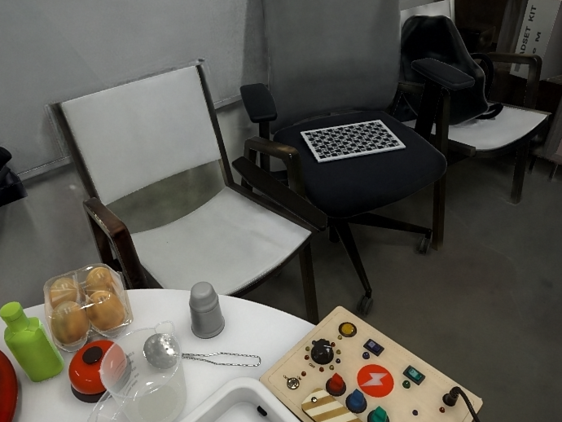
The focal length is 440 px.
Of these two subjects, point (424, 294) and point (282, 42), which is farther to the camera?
point (424, 294)

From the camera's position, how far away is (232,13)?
1.422m

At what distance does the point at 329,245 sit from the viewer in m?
1.810

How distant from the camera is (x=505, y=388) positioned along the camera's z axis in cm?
129.4

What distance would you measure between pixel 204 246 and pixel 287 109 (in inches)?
22.30

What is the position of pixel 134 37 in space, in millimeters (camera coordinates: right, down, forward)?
(-419, -496, 1242)

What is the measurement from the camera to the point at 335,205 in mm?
1193

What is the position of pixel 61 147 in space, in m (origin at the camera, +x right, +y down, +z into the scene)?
(-0.627, -0.183, 1.238)

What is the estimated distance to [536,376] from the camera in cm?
131.9

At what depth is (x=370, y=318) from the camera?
1.507m

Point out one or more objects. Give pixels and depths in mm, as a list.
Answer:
- green bottle [36,362]: 514 mm
- clear measuring cup [156,365]: 524 mm
- chair [453,147]: 1546 mm

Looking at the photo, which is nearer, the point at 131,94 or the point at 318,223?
the point at 318,223

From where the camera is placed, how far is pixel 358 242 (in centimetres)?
182.0

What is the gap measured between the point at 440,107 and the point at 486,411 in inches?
37.06

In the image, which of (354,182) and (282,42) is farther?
(282,42)

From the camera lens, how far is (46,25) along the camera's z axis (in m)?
1.080

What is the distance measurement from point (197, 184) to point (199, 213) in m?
0.268

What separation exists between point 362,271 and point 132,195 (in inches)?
32.82
